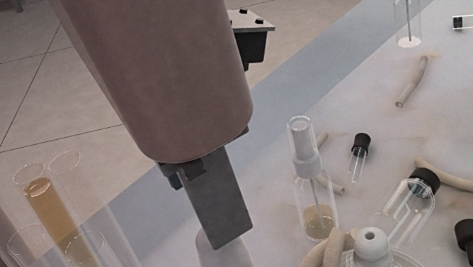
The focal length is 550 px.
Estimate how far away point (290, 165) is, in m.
0.496
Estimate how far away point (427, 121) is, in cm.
50.8
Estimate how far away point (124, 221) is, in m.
0.489
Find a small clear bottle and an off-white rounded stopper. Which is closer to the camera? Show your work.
Small clear bottle: at (411, 6), depth ≈ 58.5 cm
Off-white rounded stopper: at (375, 251), depth ≈ 28.0 cm
Compare the depths: 28.0 < 58.5
Answer: off-white rounded stopper
